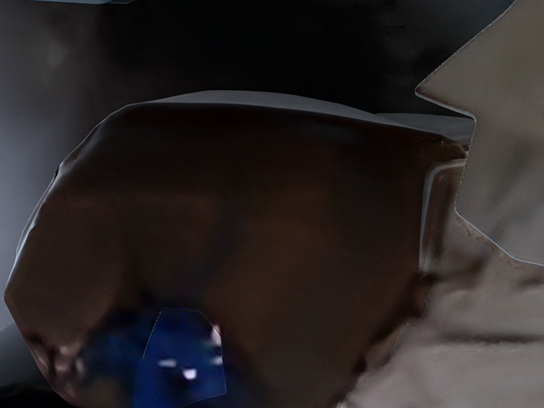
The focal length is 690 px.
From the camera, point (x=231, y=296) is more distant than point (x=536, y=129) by one hundred ninety-one millimetres.
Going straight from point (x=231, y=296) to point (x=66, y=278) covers one hundred twenty-three millimetres.
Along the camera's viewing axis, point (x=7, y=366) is seven hundred sixty-one millimetres out.
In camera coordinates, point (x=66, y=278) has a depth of five hundred thirteen millimetres.
